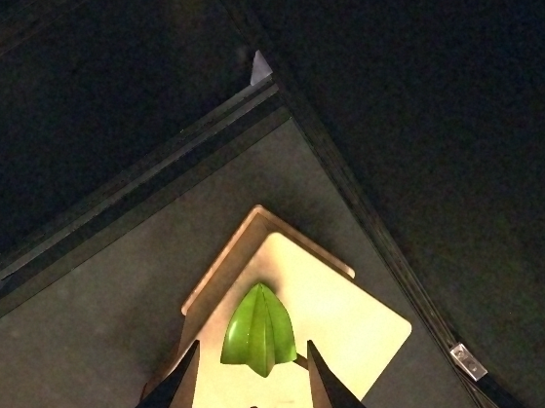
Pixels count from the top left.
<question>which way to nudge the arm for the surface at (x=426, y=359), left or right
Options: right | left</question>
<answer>right</answer>
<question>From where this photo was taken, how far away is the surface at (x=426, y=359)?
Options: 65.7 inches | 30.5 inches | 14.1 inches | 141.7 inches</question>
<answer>14.1 inches</answer>
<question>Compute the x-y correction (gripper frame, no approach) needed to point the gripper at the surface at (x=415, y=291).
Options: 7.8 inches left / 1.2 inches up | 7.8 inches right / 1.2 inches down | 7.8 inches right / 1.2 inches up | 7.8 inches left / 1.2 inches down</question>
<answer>7.8 inches right / 1.2 inches down</answer>
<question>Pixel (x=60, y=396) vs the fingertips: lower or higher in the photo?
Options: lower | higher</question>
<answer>lower</answer>
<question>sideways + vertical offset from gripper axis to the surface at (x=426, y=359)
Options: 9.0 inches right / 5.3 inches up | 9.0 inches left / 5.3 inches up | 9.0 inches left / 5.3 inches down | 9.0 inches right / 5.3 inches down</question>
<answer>9.0 inches right / 5.3 inches down</answer>
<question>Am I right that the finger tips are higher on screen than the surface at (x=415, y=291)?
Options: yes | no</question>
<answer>no</answer>
